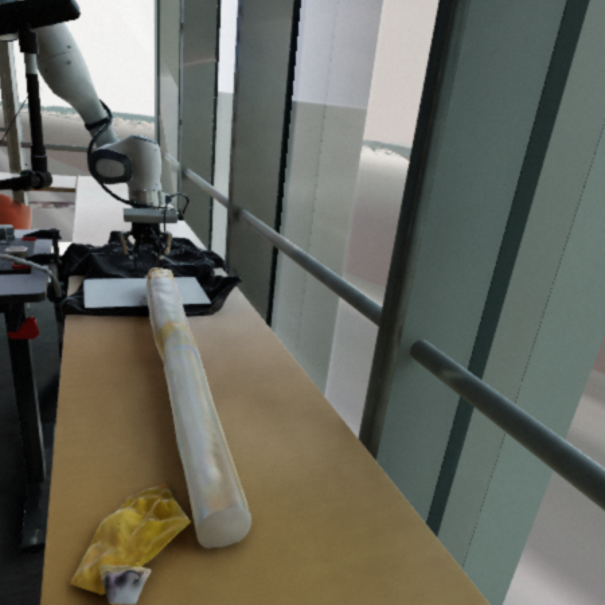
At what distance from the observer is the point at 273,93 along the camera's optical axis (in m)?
1.525

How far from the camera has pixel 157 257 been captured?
4.444ft

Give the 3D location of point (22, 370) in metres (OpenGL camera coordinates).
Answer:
(-0.815, -0.199, -1.368)

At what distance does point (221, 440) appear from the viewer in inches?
26.02

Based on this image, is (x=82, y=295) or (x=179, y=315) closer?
(x=179, y=315)

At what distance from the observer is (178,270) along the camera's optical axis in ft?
4.687

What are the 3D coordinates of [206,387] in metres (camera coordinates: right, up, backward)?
(-0.159, -0.142, -0.783)

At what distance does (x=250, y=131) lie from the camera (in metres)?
1.539

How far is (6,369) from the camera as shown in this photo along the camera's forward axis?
2.204 m

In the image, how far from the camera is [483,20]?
1.985 ft

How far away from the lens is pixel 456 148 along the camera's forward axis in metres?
0.659

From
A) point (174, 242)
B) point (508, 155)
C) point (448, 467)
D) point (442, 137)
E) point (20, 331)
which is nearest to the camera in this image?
point (442, 137)

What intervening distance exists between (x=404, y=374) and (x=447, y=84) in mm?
430

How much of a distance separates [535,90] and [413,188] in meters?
0.210

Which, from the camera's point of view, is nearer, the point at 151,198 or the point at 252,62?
the point at 151,198

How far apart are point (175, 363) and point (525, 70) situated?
69.5 centimetres

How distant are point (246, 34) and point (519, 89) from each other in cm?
103.1
